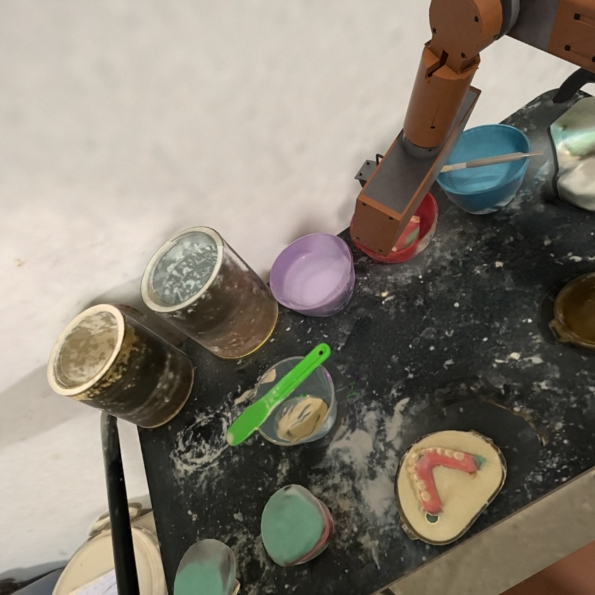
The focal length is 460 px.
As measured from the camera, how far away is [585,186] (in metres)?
0.503

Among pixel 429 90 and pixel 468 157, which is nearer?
pixel 429 90

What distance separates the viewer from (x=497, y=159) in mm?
515

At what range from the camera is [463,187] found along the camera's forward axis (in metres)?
0.598

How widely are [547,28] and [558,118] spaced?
36.7 centimetres

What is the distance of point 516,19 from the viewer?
28.6cm

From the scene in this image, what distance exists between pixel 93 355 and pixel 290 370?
299 mm

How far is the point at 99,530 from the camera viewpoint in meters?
0.989

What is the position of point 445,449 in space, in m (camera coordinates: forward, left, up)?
(0.426, -0.138, -0.142)

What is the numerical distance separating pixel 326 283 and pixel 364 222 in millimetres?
180

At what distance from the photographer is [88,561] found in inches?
35.71

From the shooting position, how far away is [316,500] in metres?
0.435

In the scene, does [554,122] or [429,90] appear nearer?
[429,90]

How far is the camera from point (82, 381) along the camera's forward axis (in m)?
0.607

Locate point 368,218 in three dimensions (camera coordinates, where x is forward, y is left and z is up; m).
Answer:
(0.422, -0.065, 0.073)

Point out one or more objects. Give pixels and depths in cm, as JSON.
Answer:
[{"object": "green plastic spatula", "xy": [268, 402], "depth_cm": 49.8}, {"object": "green-topped cast", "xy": [289, 522], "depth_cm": 42.8}, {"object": "tall brown canister", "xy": [241, 303], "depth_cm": 55.7}]

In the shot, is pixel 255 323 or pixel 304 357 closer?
pixel 304 357

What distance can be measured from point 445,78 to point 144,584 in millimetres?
935
